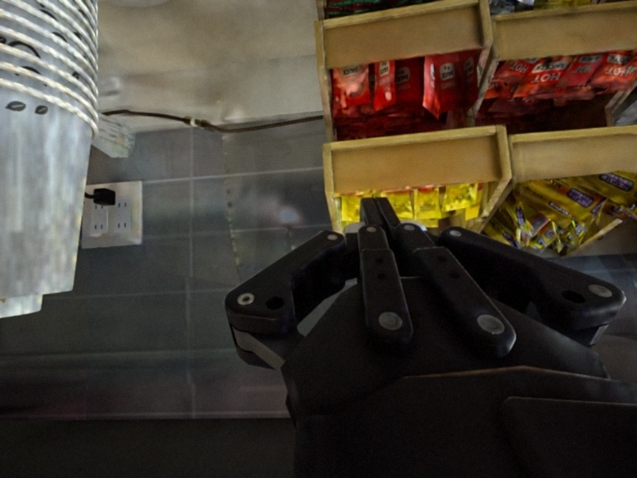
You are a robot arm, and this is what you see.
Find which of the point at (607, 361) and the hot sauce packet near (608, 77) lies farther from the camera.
My answer is the point at (607, 361).
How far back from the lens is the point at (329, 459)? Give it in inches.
Maybe 1.9 in.
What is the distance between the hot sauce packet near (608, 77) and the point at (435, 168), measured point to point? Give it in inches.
9.0 in
